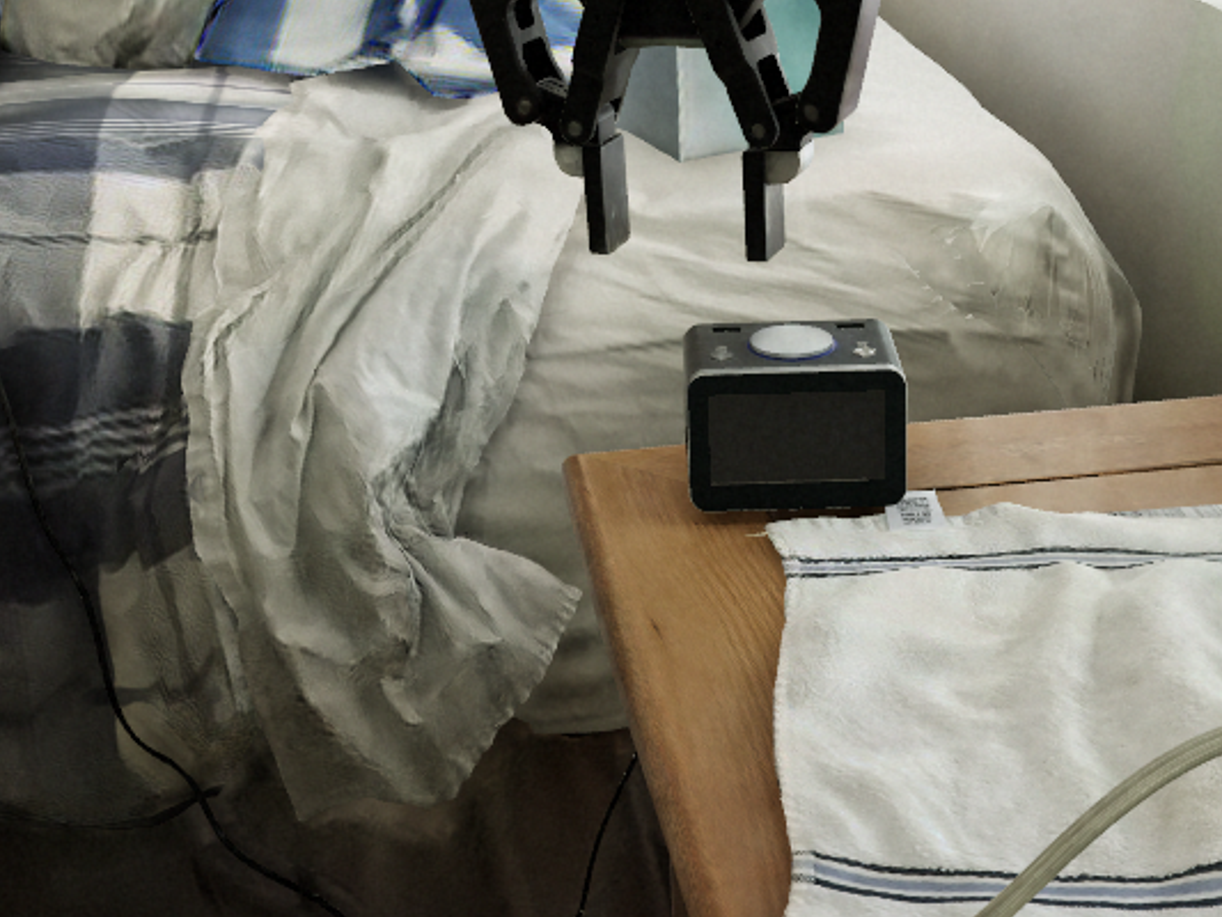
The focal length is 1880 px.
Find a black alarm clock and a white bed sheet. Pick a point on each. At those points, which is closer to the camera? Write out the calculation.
Black alarm clock: at (810, 393), depth ≈ 83.8 cm
White bed sheet: at (370, 631), depth ≈ 108.8 cm
Comparison: 83.8 < 108.8
Answer: black alarm clock
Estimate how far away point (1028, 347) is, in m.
1.231
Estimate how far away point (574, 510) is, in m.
0.887
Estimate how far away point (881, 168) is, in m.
1.251
